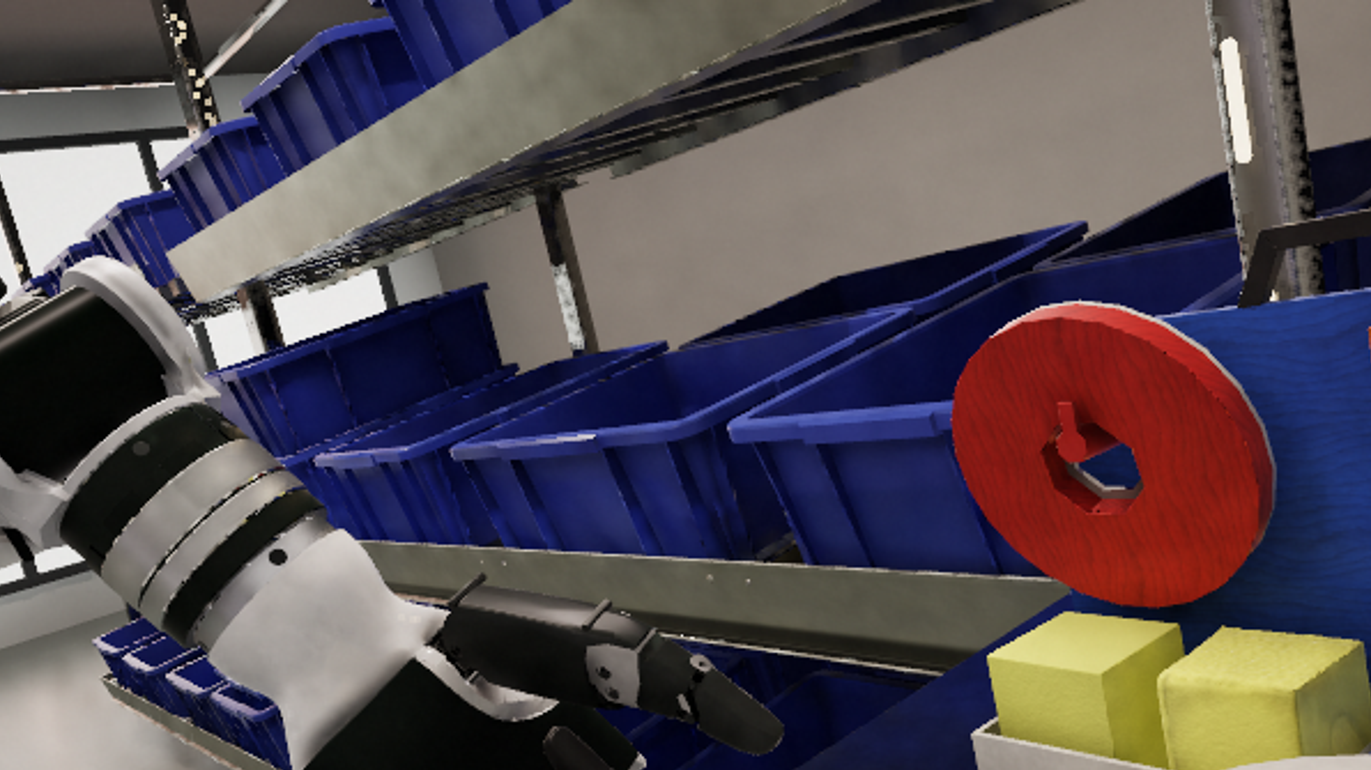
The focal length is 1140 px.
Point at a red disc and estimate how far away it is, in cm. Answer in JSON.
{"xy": [1132, 557], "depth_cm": 49.4}
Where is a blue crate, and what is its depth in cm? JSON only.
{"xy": [353, 357], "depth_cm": 191.7}
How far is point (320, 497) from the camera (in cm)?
187.8
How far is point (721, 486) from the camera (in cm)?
111.4
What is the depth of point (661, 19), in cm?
97.0
